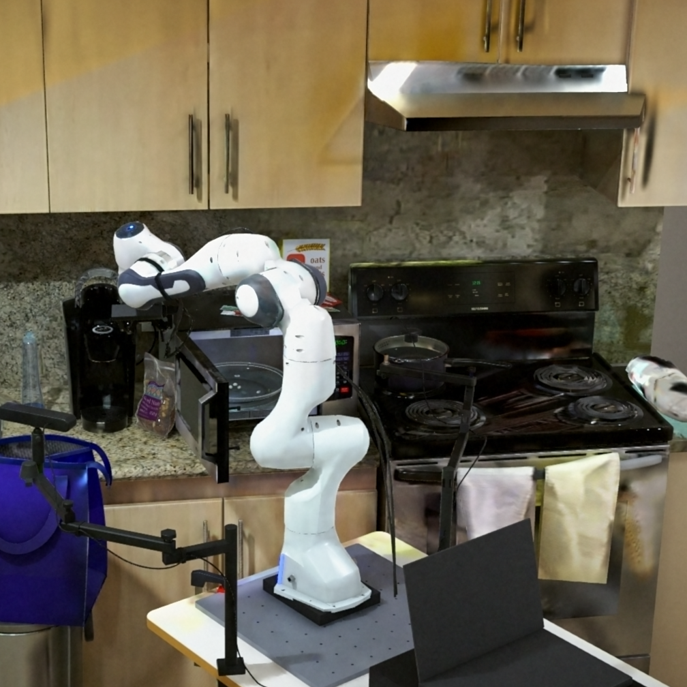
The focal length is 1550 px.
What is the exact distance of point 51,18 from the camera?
3.746 metres

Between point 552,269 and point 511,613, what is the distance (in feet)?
5.185

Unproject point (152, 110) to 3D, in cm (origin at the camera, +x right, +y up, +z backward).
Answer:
(-47.5, 58.0, -386.3)

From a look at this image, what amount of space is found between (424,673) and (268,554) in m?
1.141

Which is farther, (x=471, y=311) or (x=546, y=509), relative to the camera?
(x=471, y=311)

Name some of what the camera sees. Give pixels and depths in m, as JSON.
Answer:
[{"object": "yellow towel", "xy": [574, 493], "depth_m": 3.934}, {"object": "snack mix bag", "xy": [159, 402], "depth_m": 4.019}, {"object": "cabinet door", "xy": [292, 75], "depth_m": 3.896}]

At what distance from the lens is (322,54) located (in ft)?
12.768

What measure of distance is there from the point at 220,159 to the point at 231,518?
917mm

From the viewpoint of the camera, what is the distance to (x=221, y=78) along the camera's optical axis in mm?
3866

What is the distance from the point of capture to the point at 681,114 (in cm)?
407.6

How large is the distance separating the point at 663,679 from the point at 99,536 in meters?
2.002

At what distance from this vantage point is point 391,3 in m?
3.880

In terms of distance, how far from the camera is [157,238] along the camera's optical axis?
11.714 ft

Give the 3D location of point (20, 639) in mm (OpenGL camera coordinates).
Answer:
(-734, -673, -3532)

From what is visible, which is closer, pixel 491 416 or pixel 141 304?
pixel 141 304

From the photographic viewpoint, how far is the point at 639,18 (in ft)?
13.028

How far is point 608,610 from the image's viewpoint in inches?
163.96

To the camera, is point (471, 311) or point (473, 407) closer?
point (473, 407)
